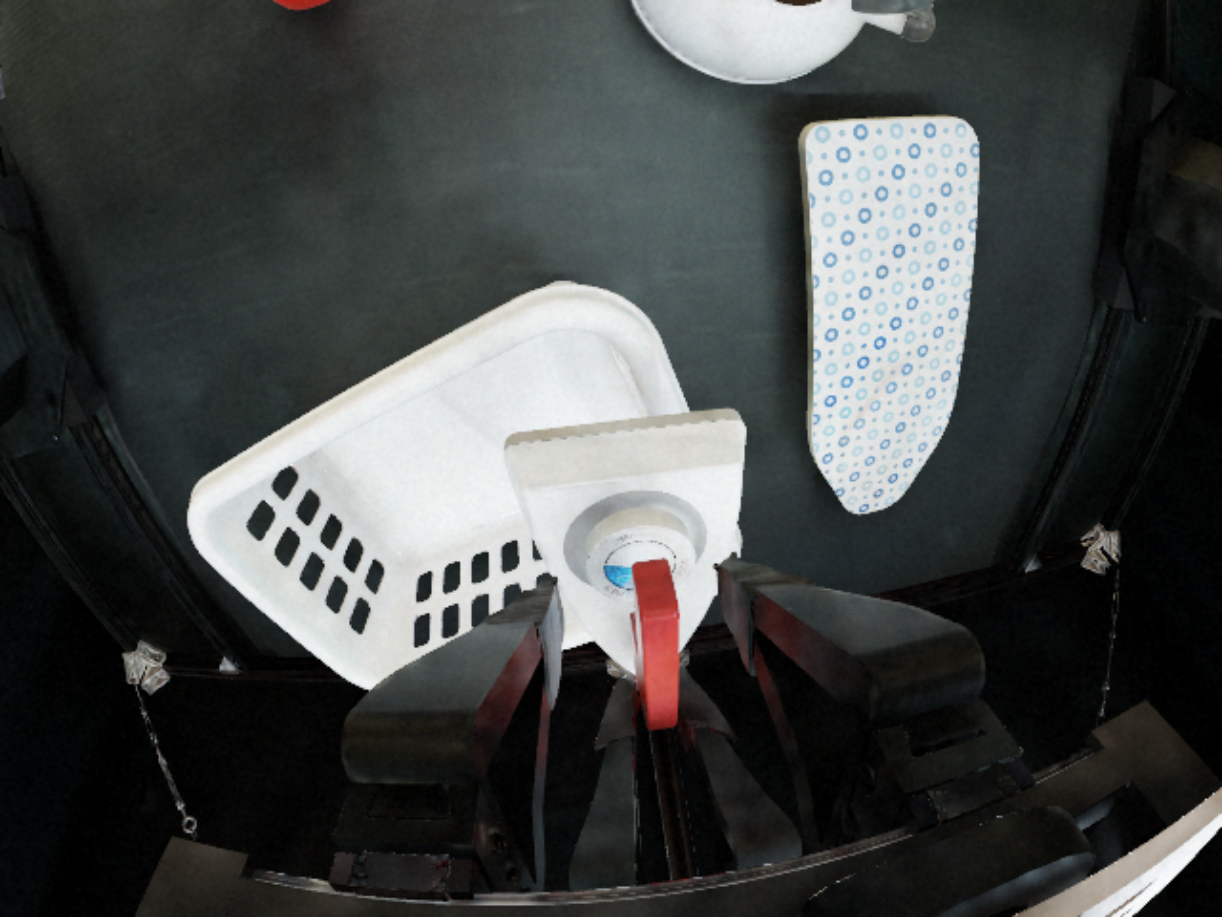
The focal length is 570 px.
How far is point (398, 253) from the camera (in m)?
0.291
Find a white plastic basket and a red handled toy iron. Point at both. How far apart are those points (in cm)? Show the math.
White plastic basket: at (464, 398), depth ≈ 34.4 cm
Red handled toy iron: at (621, 505), depth ≈ 17.3 cm
Gap in the image plane ≈ 10.7 cm
Depth gap = 34.4 − 17.3 = 17.1 cm
Total distance = √(gap in the image plane² + depth gap²) = √(10.7² + 17.1²) = 20.2 cm
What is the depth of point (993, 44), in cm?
22.8
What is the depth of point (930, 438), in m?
0.362
